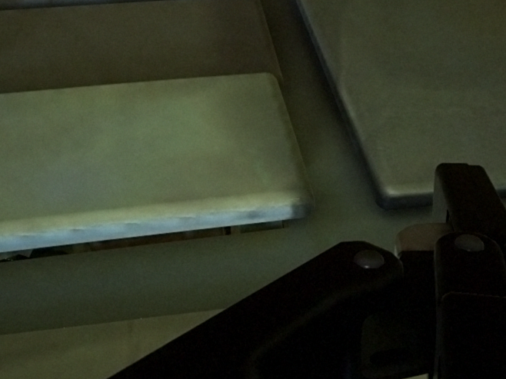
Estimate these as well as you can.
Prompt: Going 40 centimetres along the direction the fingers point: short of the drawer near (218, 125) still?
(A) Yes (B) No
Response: (B)

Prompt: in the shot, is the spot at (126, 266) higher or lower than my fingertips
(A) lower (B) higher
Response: (A)

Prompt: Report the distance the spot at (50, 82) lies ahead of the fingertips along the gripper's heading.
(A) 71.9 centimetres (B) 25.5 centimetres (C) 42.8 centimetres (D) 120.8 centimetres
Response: (B)

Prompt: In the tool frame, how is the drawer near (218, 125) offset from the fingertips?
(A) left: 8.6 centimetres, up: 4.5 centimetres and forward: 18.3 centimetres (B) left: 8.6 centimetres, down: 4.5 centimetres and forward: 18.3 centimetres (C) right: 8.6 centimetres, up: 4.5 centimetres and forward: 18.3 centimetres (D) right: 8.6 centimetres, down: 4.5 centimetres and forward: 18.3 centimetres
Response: (B)

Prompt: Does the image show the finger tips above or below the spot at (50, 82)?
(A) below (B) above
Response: (A)

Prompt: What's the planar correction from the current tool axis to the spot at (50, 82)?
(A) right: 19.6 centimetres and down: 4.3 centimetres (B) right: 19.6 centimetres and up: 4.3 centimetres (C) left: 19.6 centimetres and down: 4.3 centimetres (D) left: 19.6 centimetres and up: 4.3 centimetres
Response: (C)

